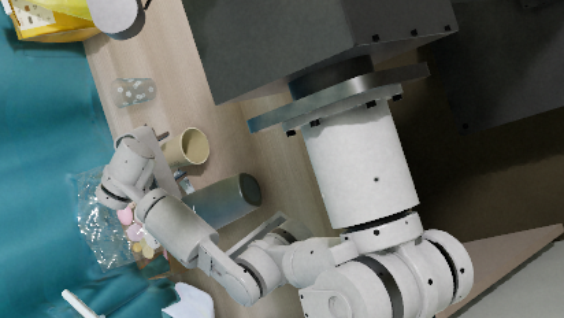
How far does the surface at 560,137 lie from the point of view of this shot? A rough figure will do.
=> 2.0 meters.
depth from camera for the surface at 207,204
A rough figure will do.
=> 1.5 meters.
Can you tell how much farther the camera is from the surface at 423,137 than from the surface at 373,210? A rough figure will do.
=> 1.3 meters.
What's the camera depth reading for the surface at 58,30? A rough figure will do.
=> 1.6 meters.
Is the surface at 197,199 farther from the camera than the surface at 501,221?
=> No.
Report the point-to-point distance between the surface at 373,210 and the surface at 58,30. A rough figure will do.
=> 0.9 meters.
